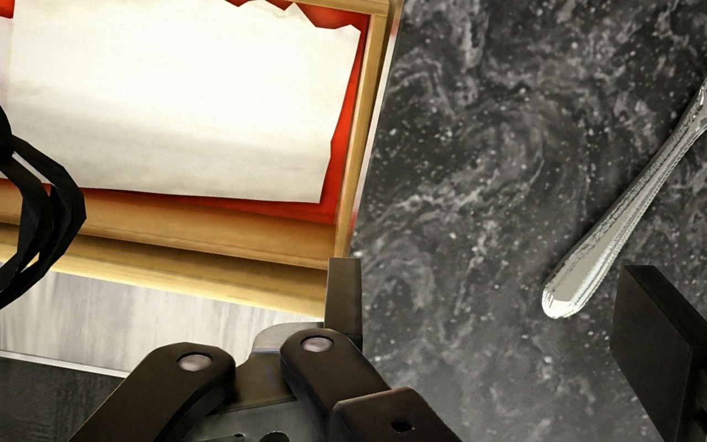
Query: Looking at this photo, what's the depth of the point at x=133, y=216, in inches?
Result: 18.0 in or so.
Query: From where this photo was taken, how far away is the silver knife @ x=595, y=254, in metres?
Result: Its depth is about 0.334 m.
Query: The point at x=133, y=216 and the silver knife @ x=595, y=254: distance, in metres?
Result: approx 0.268 m
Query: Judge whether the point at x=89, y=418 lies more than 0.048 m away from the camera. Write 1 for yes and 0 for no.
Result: 1
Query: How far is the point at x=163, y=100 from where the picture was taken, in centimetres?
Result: 45.9 cm or so.
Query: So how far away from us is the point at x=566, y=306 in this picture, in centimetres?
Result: The depth is 34.4 cm.
